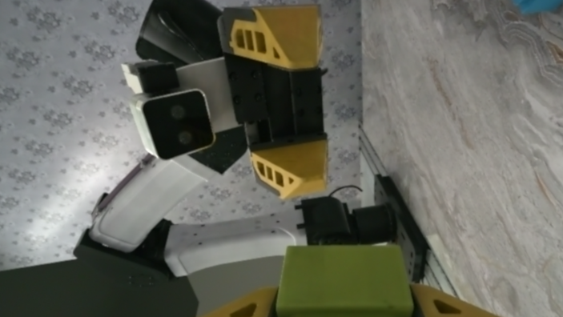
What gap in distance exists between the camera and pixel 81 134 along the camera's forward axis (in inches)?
30.00

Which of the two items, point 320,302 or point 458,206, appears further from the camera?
point 458,206

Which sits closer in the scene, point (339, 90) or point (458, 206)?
point (458, 206)

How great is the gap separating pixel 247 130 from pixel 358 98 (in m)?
0.515

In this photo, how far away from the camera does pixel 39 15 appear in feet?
2.156

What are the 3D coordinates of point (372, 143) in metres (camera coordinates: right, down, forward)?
(0.194, -0.028, 0.635)

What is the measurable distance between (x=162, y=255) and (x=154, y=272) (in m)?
0.025

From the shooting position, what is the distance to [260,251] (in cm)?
48.0

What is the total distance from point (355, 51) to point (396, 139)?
0.903ft

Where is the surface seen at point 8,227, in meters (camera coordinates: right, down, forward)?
(-0.617, 0.171, 0.875)

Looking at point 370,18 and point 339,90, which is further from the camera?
point 339,90

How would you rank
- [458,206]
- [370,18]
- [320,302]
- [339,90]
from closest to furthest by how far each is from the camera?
[320,302], [458,206], [370,18], [339,90]

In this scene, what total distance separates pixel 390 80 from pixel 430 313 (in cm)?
45.6

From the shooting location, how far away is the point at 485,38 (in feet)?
0.755

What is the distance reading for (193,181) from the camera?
15.24 inches

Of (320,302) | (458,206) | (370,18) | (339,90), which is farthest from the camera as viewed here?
(339,90)

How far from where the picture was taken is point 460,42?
26.6 cm

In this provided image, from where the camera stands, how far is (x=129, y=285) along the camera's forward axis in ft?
1.558

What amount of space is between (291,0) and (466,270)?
0.555 metres

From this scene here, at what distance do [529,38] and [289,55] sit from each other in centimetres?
15.4

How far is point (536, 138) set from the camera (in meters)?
0.184

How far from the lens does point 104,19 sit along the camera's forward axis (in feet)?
2.158

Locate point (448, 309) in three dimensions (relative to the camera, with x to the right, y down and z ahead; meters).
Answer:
(0.041, 0.036, 0.069)
